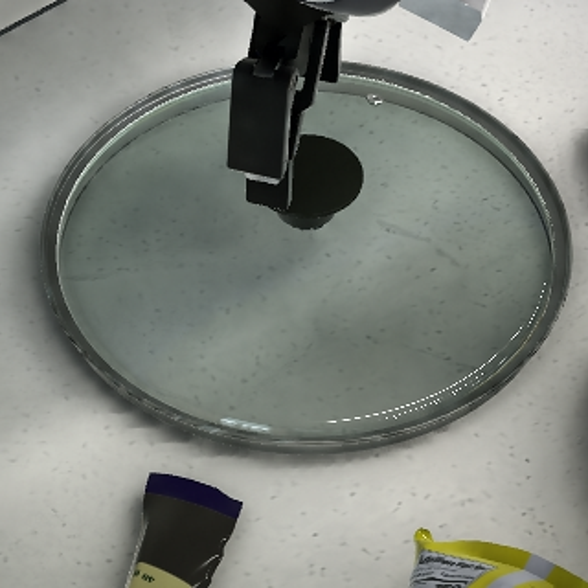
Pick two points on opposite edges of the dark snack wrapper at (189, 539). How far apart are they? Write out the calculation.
Physical span: about 4.1 cm
Endpoints: (141, 529), (223, 546)
Span in the image = sqrt((223 - 141)^2 + (546 - 529)^2) = 84 px
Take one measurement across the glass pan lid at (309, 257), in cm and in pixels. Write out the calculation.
Physical span: about 27.7 cm
Endpoints: (40, 257), (573, 257)
Span in the image = 573 - 40 = 533 px
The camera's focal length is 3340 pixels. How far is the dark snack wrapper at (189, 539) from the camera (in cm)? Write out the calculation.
Depth = focal length * physical span / span in the image = 3340 * 4.1 / 84 = 163.0 cm
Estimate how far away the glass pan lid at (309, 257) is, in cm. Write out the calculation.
Depth = focal length * physical span / span in the image = 3340 * 27.7 / 533 = 173.6 cm
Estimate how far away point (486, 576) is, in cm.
150.3
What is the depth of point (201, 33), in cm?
186.8
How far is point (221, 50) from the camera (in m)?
1.859
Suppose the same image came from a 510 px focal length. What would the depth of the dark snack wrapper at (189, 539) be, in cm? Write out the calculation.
Depth = focal length * physical span / span in the image = 510 * 4.1 / 84 = 24.9 cm
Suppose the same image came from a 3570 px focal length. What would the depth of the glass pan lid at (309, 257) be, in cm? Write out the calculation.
Depth = focal length * physical span / span in the image = 3570 * 27.7 / 533 = 185.5 cm
